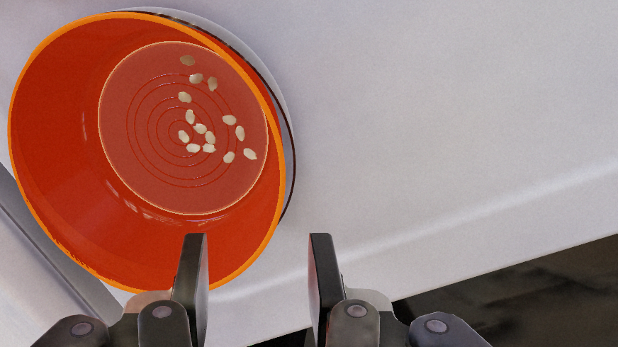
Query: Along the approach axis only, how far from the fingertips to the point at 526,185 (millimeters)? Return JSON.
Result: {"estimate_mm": 100}
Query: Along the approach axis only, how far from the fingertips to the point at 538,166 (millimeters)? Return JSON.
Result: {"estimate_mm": 98}
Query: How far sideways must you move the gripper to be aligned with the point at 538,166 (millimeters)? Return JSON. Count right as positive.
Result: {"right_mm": 131}
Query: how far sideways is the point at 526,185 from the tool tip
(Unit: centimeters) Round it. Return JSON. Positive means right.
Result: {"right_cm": 13}
